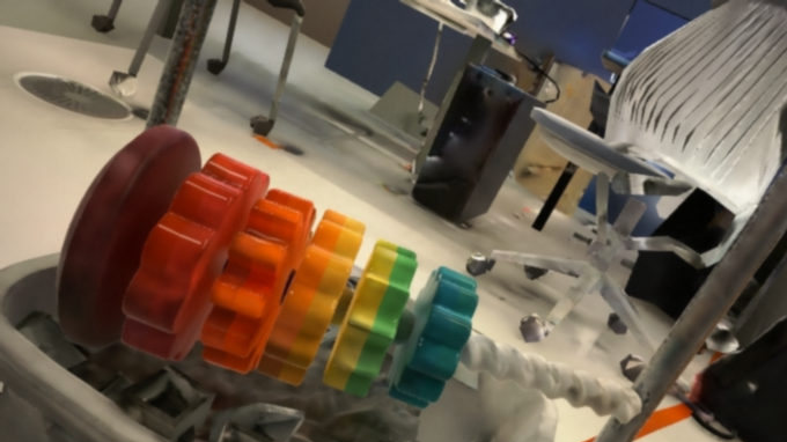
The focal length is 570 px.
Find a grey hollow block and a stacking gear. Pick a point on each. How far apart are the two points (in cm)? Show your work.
Grey hollow block: pixel (151, 400), depth ≈ 31.0 cm
Stacking gear: pixel (453, 299), depth ≈ 38.2 cm
Offset in the image plane ≈ 17.3 cm
Depth offset = 38.2 − 31.0 = 7.2 cm
Total distance = √(offset in the image plane² + depth offset²) = √(17.3² + 7.2²) = 18.7 cm
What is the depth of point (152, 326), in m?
0.341
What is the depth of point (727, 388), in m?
1.440
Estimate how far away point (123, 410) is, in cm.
29.1
